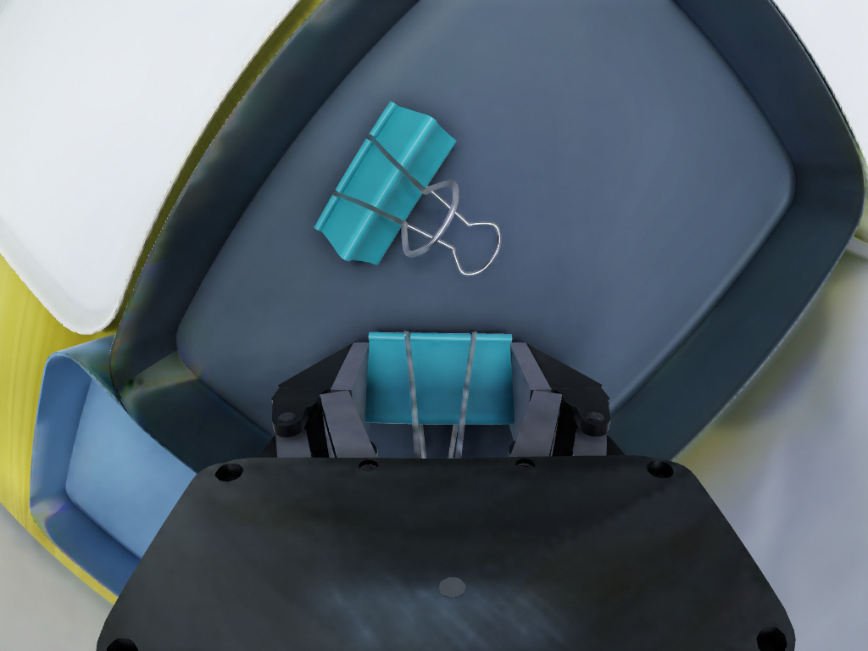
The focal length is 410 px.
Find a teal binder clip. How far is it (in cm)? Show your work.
Pixel: (408, 384)
Edges: (366, 394), (512, 394)
Size in the image = 512 - 366 = 146 px
Real size ≈ 4.9 cm
Distance = focal length × real size / size in the image = 410 × 4.9 / 146 = 13.8 cm
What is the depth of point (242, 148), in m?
0.11
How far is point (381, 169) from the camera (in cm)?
12.1
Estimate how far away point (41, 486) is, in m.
0.16
